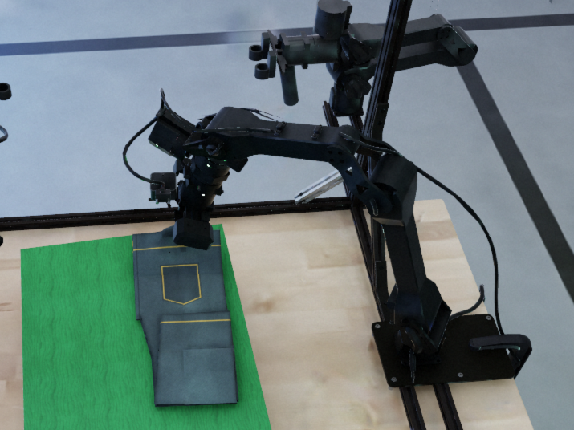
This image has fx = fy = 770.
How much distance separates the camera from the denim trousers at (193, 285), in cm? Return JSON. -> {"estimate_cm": 127}
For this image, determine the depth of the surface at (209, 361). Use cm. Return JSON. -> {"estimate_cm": 117}
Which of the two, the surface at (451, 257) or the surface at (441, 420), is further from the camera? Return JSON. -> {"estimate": "surface at (451, 257)"}
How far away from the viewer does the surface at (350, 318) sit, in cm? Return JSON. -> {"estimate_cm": 138}
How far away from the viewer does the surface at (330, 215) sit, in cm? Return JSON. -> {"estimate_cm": 154}
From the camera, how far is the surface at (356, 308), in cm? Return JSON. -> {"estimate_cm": 140}
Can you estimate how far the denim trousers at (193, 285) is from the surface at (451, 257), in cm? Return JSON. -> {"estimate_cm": 52}
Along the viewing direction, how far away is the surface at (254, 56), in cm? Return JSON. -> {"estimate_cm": 156}
